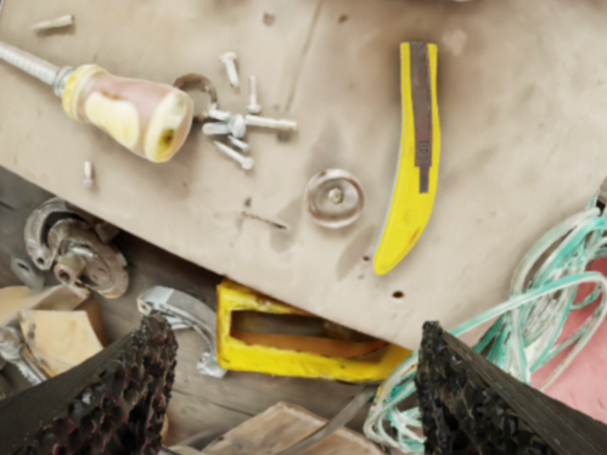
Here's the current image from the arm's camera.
Moving forward 20 cm along where it's aimed, does the hand stay short of the yellow utility knife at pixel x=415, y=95?
Answer: nope
What move in the plane perpendicular to the gripper's axis makes the tool tip face the yellow utility knife head-on? Reply in plain English.
Answer: Approximately 4.8 cm to the right and 5.2 cm up.
Operator question: is the spot at pixel x=39, y=213 on the right of the gripper?
Answer: nope
Looking at this frame, should the TCP go left to align with the spot at pixel x=26, y=296?
Answer: yep
how far do the fingers have to go forward to get to the spot at pixel x=26, y=296
Reply in plain English.
Answer: About 17.9 cm.
